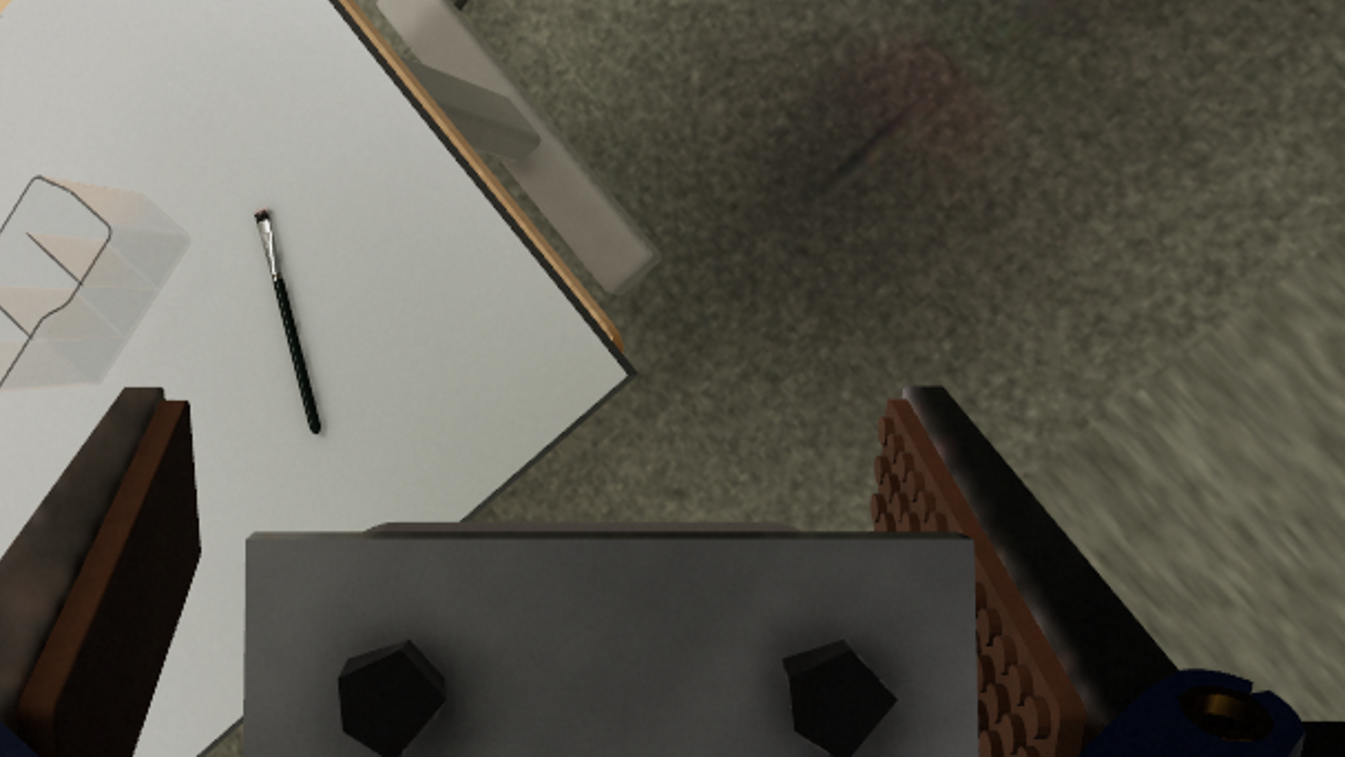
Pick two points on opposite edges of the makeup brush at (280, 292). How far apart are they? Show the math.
Real size ≈ 15.0 cm
Endpoints: (259, 208), (316, 433)
Size in pixels = sqrt((316 - 259)^2 + (433 - 208)^2) = 232 px
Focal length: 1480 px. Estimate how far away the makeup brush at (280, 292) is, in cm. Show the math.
Depth = focal length * real size / size in pixels = 1480 * 15.0 / 232 = 95.7 cm
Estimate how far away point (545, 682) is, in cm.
5.5
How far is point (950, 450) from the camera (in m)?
0.15
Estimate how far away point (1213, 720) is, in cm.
10.5
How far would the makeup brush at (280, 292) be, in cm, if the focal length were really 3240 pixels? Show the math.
Depth = focal length * real size / size in pixels = 3240 * 15.0 / 232 = 209.5 cm
